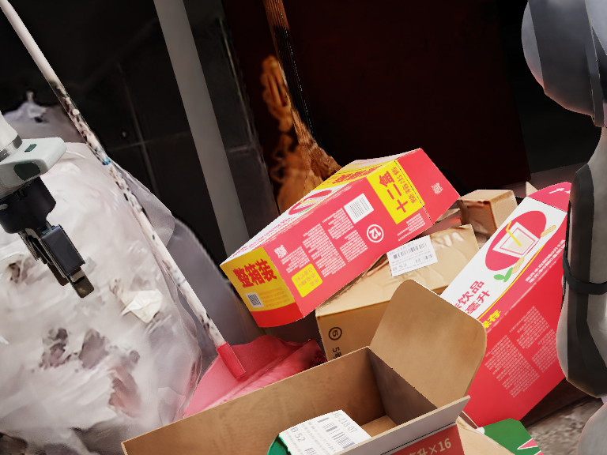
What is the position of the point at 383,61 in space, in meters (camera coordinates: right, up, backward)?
(0.163, 0.338, -2.123)

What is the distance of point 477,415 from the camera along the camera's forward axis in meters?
1.514

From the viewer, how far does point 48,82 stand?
1914 millimetres

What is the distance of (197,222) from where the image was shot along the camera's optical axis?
6.619ft

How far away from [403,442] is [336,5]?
47.77 inches

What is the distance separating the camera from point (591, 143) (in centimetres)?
236.2

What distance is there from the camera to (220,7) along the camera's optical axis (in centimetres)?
212.1

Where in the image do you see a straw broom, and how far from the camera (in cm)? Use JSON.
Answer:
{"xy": [312, 152], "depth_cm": 211.2}

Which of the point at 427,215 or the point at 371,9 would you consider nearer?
the point at 427,215

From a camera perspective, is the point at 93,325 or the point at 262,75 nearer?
the point at 93,325

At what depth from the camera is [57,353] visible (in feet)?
5.433

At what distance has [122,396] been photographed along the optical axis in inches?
67.51

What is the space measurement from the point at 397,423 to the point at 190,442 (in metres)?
0.263

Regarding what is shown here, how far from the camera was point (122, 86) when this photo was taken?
6.397 ft

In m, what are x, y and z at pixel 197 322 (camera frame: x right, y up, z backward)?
(-0.212, -0.190, -2.081)

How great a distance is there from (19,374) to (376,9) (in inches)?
39.56

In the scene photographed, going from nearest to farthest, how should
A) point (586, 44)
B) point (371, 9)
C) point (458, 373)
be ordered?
point (586, 44)
point (458, 373)
point (371, 9)

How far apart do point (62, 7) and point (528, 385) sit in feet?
3.513
